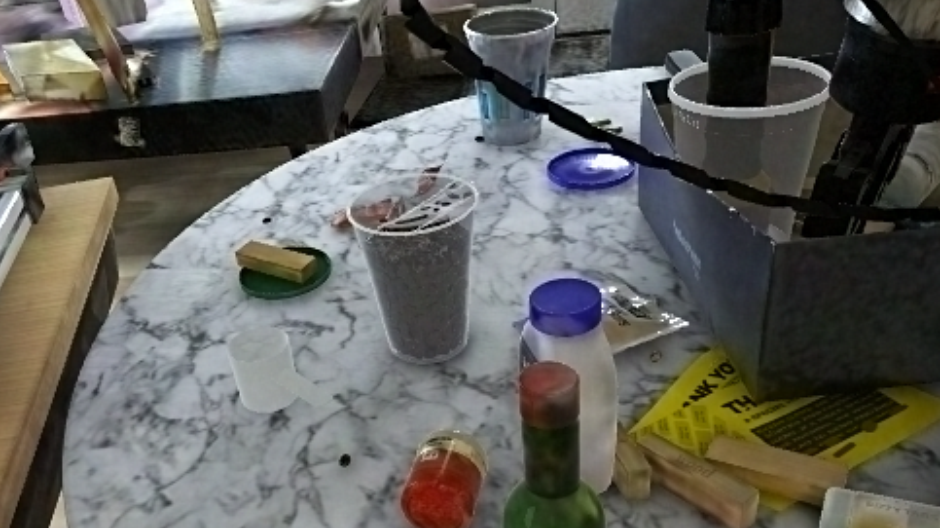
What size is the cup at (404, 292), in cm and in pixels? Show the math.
Actual size: about 14.2 cm
Opposite edges: (399, 358), (415, 173)
Apparent size = sqrt((415 - 399)^2 + (358 - 173)^2) = 186 px
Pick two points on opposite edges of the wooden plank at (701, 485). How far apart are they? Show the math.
Actual size: about 7.4 cm
Opposite edges: (640, 451), (754, 515)
Apparent size = sqrt((754 - 640)^2 + (515 - 451)^2) = 131 px
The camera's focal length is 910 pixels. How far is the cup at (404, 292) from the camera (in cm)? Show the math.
Distance = focal length * actual size / apparent size = 910 * 14.2 / 186 = 69.5 cm
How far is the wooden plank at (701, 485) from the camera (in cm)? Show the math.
Distance = focal length * actual size / apparent size = 910 * 7.4 / 131 = 51.4 cm
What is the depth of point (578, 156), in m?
0.957
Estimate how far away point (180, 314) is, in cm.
81.8
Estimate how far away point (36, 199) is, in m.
0.906
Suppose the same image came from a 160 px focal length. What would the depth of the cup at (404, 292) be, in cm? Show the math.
Distance = focal length * actual size / apparent size = 160 * 14.2 / 186 = 12.2 cm
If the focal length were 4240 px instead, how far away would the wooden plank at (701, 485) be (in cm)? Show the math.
Distance = focal length * actual size / apparent size = 4240 * 7.4 / 131 = 239.5 cm
